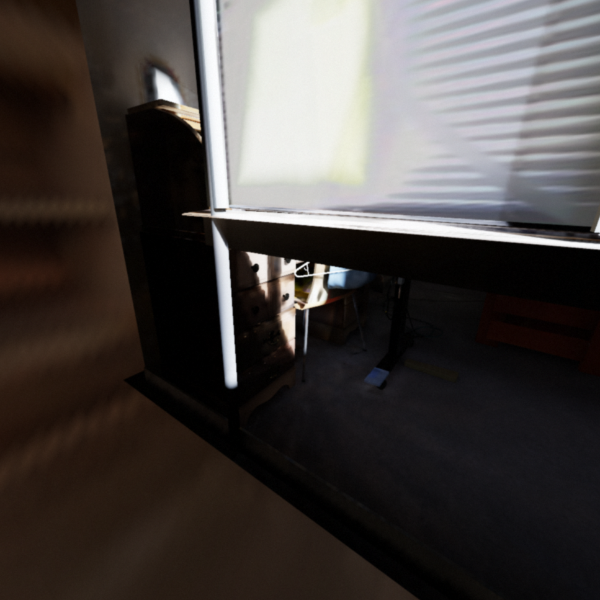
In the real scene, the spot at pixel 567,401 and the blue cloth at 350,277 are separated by 122.3 cm, point to point.
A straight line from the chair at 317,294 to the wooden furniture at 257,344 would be 37.0 cm long.
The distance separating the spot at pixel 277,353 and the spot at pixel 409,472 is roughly 65.4 cm.
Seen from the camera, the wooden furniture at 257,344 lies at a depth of 111.3 cm.
